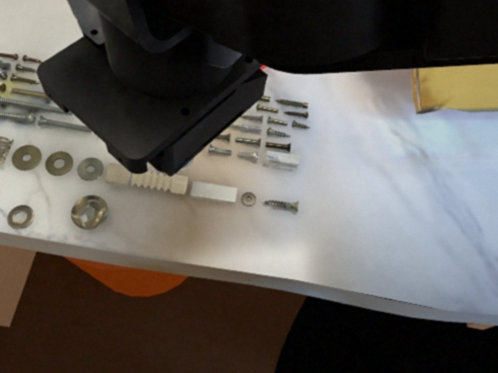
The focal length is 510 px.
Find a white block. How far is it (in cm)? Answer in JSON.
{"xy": [229, 191], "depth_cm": 38.2}
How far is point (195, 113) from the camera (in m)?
0.21
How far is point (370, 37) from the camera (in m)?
0.13
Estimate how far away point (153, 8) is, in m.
0.16
